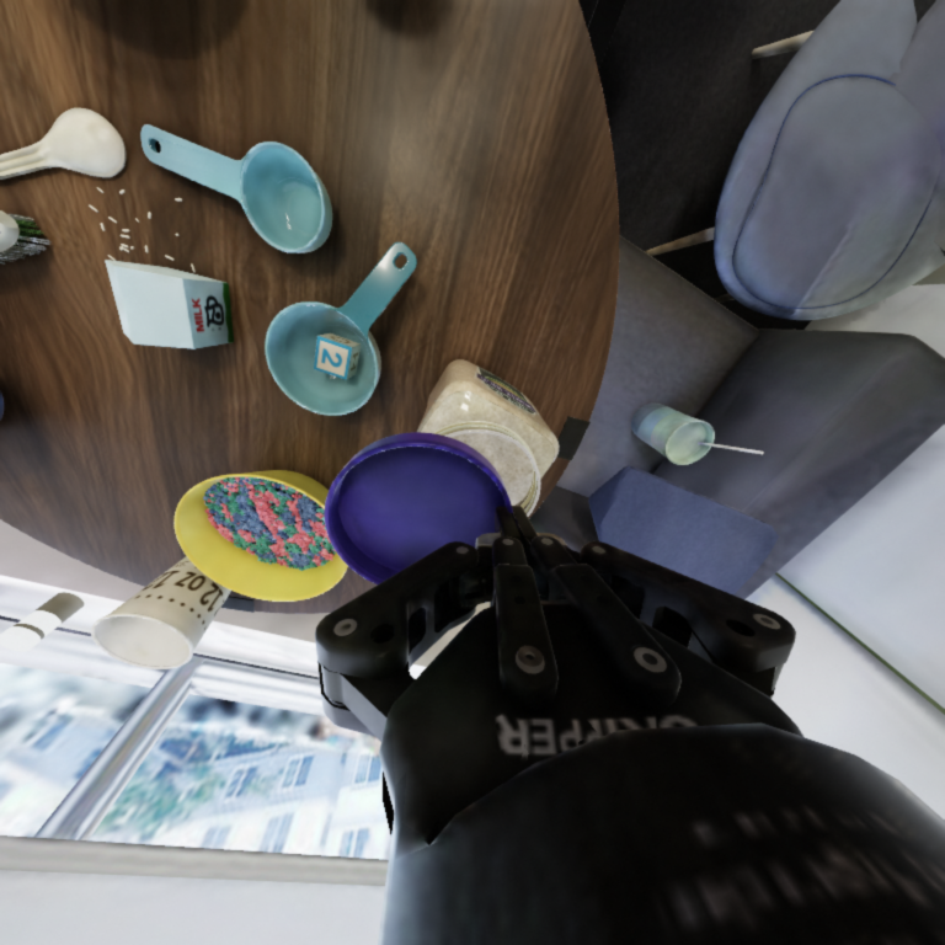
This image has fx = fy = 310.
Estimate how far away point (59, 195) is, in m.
0.248
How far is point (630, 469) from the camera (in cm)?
76.1
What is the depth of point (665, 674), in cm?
6.2
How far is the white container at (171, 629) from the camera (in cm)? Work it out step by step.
True span ≈ 8.9 cm
Edge pixels: (142, 588), (191, 657)
Span in the image = √((191 - 142)² + (657 - 588)²) = 85 px
Depth = focal length × true span / span in the image = 310 × 8.9 / 85 = 32.5 cm
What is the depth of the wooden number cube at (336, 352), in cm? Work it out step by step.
True span ≈ 3.9 cm
Edge pixels: (330, 375), (342, 337)
Span in the image = √((342 - 330)² + (375 - 337)²) = 40 px
Depth = focal length × true span / span in the image = 310 × 3.9 / 40 = 30.2 cm
